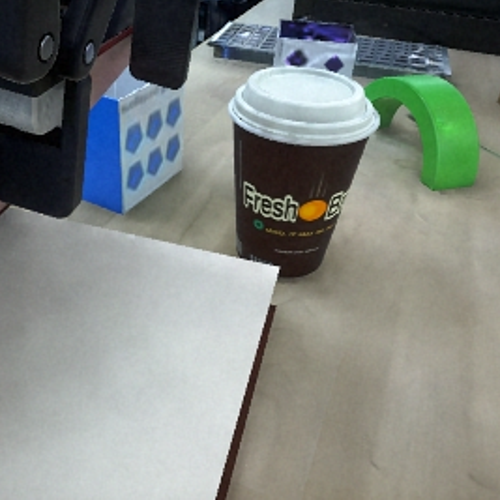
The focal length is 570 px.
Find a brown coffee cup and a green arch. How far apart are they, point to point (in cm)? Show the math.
Brown coffee cup: at (281, 175), depth ≈ 32.5 cm
Green arch: at (457, 156), depth ≈ 47.0 cm
Difference across the image ≈ 17.7 cm
Depth difference = 47.0 − 32.5 = 14.5 cm
Distance = √(difference across the image² + depth difference²) = √(17.7² + 14.5²) = 22.9 cm
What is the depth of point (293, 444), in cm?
27.3
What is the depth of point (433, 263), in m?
0.395
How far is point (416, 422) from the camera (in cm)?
28.5
